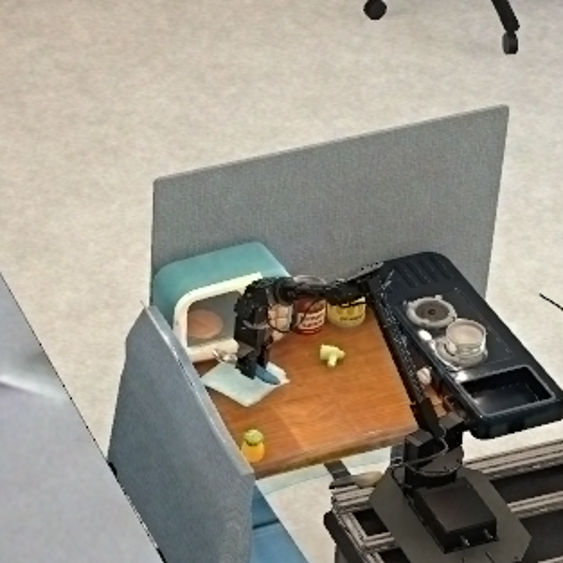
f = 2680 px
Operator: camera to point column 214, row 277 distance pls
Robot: About 14.7 ft
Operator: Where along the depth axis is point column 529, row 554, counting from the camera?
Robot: About 13.8 ft
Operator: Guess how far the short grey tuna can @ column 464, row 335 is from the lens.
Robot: About 14.9 ft
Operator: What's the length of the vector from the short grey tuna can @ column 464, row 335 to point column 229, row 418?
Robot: About 1.4 ft
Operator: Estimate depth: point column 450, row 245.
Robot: About 15.8 ft
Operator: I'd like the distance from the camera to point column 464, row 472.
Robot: About 14.0 ft
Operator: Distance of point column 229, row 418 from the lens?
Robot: About 14.6 ft
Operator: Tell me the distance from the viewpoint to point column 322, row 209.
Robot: About 15.2 ft
